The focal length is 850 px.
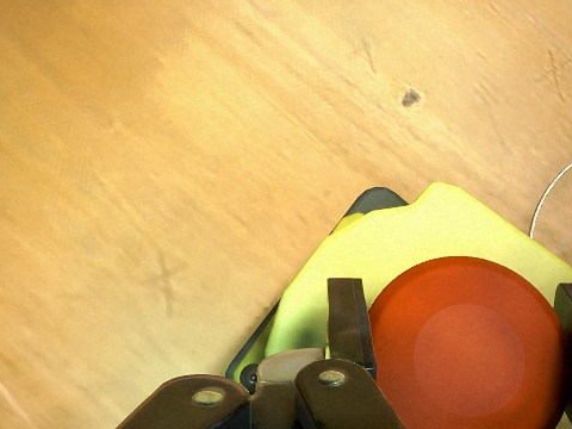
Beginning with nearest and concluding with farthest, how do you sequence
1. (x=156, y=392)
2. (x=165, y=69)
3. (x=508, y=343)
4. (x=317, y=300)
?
(x=156, y=392)
(x=508, y=343)
(x=317, y=300)
(x=165, y=69)

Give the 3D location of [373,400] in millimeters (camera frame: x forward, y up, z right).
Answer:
(119, -26, 12)

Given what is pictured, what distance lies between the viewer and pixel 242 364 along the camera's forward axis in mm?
215

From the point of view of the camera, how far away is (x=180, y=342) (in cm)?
26.7

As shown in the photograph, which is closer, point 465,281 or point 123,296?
point 465,281

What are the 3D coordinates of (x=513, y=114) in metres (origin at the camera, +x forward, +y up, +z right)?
(0.284, 0.033, 0.076)

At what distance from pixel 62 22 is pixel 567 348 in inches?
8.14

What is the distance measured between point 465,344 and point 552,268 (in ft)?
0.156

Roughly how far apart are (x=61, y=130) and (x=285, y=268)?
0.088 meters

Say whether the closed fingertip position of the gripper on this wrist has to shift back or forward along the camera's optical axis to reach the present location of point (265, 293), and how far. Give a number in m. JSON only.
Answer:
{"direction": "forward", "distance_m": 0.097}

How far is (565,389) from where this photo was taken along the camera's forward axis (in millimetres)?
157

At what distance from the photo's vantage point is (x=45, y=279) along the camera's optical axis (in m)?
0.272

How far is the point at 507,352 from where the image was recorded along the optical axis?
156 mm

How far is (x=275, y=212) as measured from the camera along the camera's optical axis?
27.7 cm

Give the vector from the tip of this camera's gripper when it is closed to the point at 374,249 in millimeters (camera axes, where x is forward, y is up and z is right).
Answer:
(20, 15, -13)

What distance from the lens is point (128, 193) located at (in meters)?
0.279

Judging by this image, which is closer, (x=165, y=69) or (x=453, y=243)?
(x=453, y=243)

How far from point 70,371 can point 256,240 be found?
0.071 m

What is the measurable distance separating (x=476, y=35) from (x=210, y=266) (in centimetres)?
12.0

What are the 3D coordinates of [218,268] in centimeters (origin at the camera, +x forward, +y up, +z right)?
(27.3, -1.7, -2.2)

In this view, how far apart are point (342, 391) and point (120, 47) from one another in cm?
19.8

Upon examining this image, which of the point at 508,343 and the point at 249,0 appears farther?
the point at 249,0

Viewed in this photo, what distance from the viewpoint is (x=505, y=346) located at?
0.157m

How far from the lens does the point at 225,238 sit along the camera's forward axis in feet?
0.902

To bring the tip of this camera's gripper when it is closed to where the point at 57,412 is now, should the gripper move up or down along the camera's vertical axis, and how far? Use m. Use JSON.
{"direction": "down", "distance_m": 0.038}

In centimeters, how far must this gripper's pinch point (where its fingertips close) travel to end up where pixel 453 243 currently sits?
2.7

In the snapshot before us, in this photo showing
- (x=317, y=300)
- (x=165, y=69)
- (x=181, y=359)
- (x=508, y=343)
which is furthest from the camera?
(x=165, y=69)
